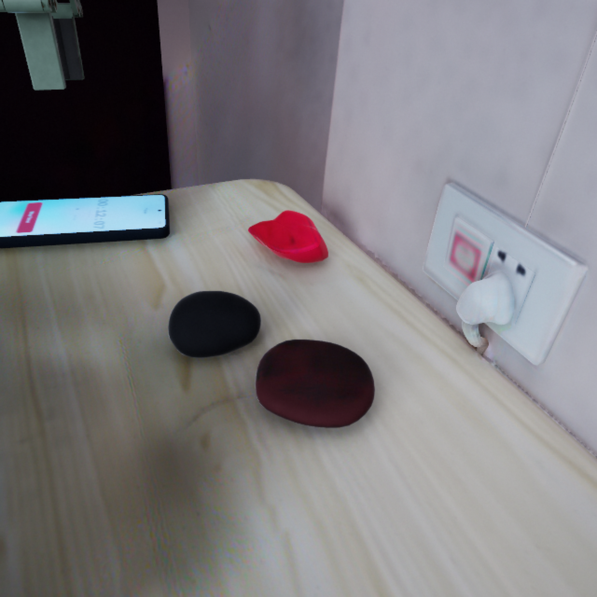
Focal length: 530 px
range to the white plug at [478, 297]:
33.0 cm
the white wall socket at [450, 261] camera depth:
38.4 cm
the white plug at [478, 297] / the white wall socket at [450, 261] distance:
6.0 cm
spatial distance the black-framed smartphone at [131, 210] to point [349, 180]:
20.9 cm
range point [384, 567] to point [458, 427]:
10.4 cm
